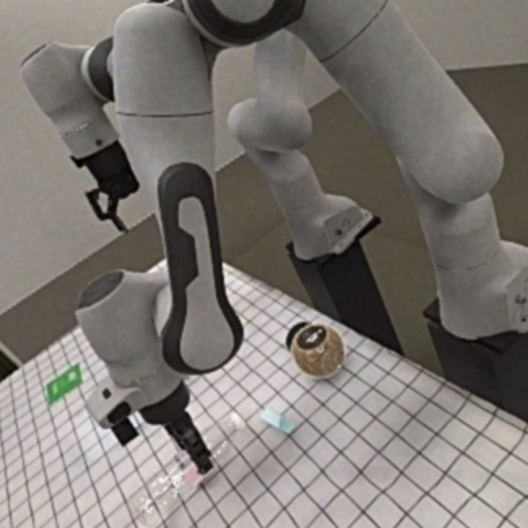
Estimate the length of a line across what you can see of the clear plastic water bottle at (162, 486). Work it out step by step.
True size ≈ 5.8 cm
Edge pixels: (152, 476), (178, 502)
Size in pixels = √((178 − 152)² + (502 − 476)²) = 37 px
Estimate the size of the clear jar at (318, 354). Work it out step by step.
True size ≈ 9.8 cm
Edge pixels: (318, 323), (318, 378)
Size in pixels = 378 − 323 = 55 px
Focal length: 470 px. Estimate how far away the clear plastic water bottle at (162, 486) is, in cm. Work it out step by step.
Depth = focal length × true size / size in pixels = 470 × 5.8 / 37 = 73.7 cm
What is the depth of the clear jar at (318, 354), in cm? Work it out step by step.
Depth = focal length × true size / size in pixels = 470 × 9.8 / 55 = 83.7 cm
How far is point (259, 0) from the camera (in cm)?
44.8
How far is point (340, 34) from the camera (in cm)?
53.5
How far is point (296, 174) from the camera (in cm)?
107.7
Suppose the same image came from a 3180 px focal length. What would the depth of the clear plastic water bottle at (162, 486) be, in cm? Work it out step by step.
Depth = focal length × true size / size in pixels = 3180 × 5.8 / 37 = 498.5 cm
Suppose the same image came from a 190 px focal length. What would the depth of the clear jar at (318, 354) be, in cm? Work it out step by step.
Depth = focal length × true size / size in pixels = 190 × 9.8 / 55 = 33.9 cm
